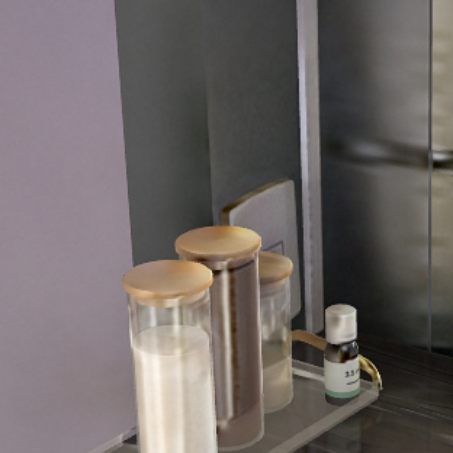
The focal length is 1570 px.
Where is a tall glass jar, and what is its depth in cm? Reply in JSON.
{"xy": [179, 343], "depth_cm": 104.8}
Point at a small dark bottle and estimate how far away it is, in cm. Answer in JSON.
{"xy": [336, 384], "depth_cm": 120.0}
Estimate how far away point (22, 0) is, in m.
1.29
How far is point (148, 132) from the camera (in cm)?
123.0
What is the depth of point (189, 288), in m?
1.03
